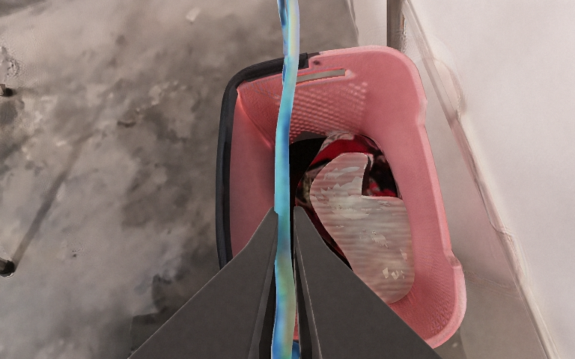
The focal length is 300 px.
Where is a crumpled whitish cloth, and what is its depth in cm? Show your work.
Position in the image: (332, 198)
Endpoints: (329, 162), (411, 287)
Span in the image = sqrt((411 - 329)^2 + (287 - 162)^2) = 149 px
Real span ≈ 27.2 cm
Distance = focal length * real span / span in the image = 300 * 27.2 / 149 = 54.8 cm
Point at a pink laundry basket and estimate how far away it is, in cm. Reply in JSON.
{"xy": [355, 100], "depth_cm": 55.9}
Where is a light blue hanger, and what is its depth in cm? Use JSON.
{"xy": [284, 293], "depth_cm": 8.6}
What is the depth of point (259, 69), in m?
0.447
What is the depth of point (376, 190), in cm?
59.9
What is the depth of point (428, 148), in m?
0.418
